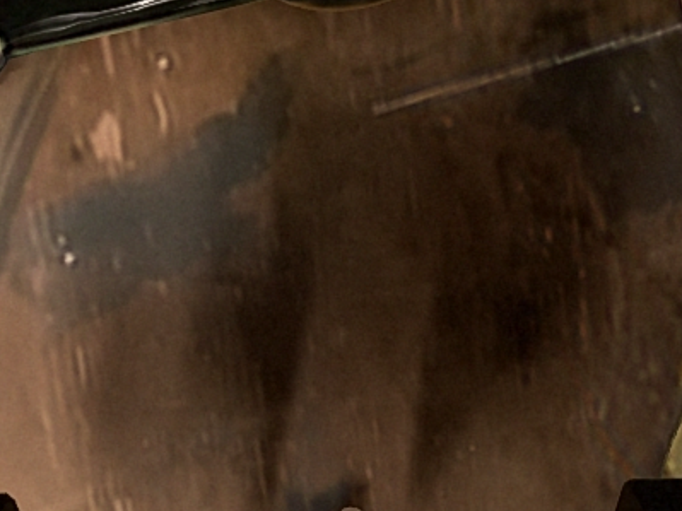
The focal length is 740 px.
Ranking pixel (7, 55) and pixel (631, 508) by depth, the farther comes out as pixel (7, 55).
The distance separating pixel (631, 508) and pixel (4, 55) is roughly 6 inches.
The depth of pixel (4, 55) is 6 inches.
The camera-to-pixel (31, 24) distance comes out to 6 inches.
